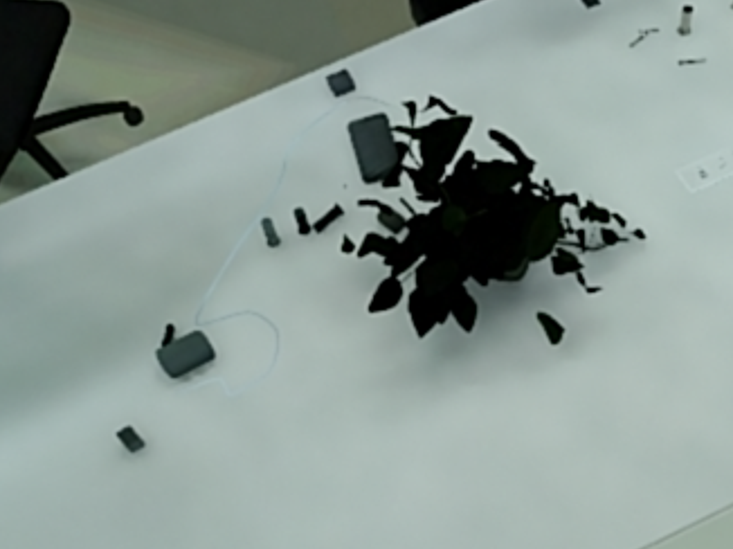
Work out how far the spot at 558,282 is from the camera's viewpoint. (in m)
2.03
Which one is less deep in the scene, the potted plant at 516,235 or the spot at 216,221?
potted plant at 516,235
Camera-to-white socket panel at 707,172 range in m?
2.10
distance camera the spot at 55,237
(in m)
2.22
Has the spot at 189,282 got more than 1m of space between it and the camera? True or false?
true
